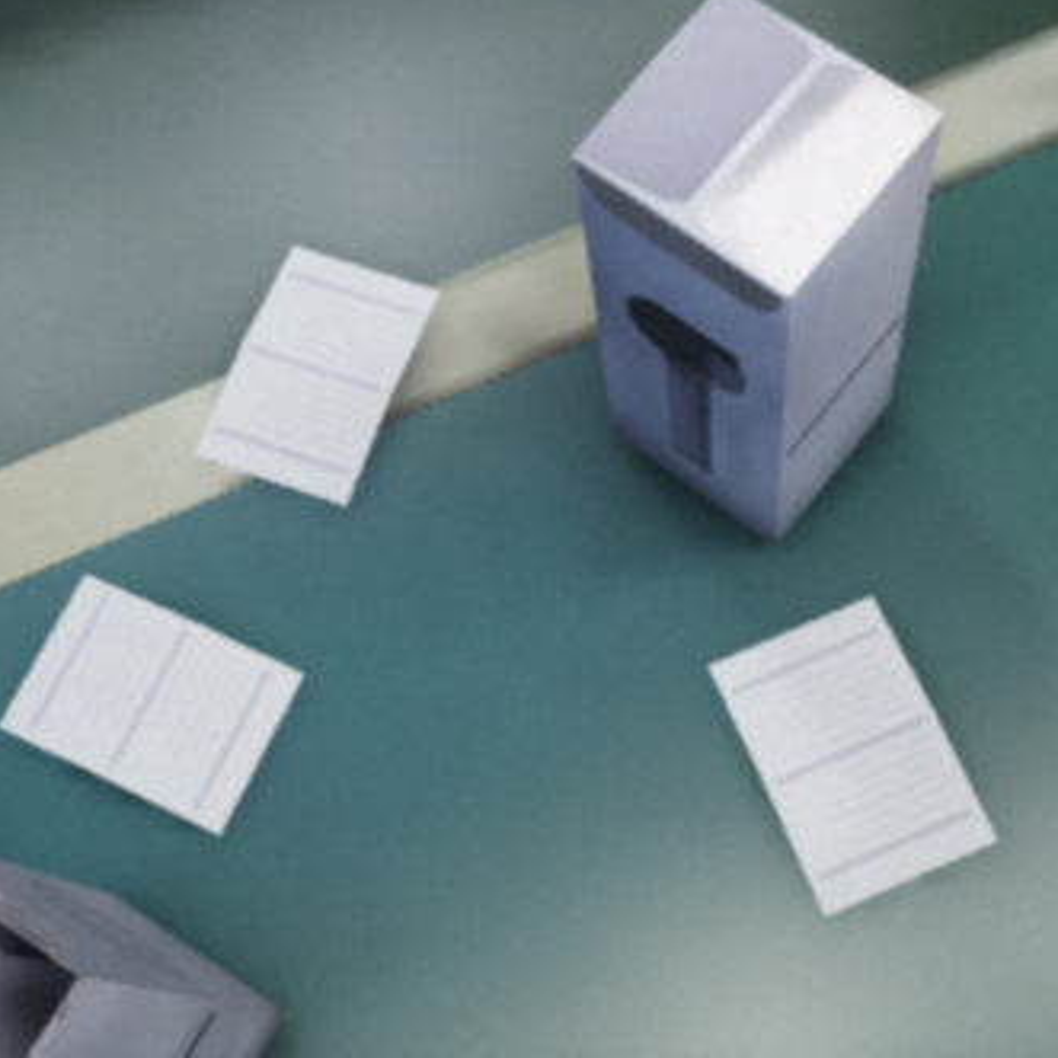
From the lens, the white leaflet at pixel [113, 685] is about 0.630m away.
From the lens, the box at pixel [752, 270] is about 0.464m away.
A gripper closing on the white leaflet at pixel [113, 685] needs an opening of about 0.057m.
